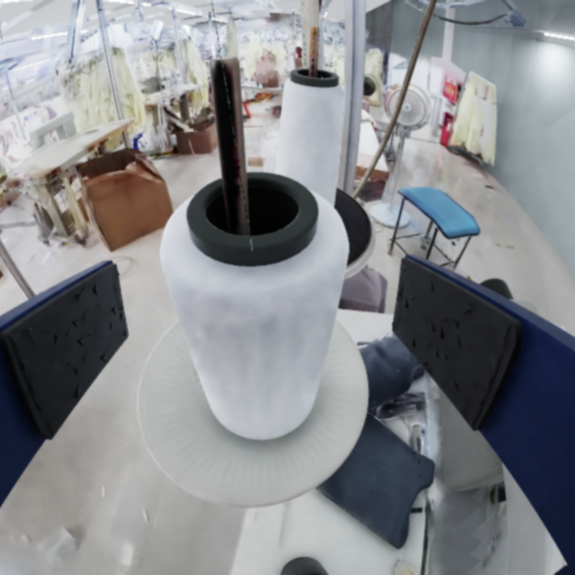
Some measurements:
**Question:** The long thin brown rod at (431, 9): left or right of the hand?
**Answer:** right

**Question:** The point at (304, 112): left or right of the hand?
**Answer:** right

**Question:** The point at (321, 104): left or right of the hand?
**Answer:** right

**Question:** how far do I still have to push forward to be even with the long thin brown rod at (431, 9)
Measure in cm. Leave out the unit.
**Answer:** 13.1

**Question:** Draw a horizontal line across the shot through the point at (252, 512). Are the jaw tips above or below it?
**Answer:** above

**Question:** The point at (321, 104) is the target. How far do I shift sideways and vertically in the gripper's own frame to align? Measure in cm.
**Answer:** right: 3.4; up: 8.2

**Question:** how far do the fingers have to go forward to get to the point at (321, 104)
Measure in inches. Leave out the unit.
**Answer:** 3.1

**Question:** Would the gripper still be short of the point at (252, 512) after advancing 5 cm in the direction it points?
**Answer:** yes

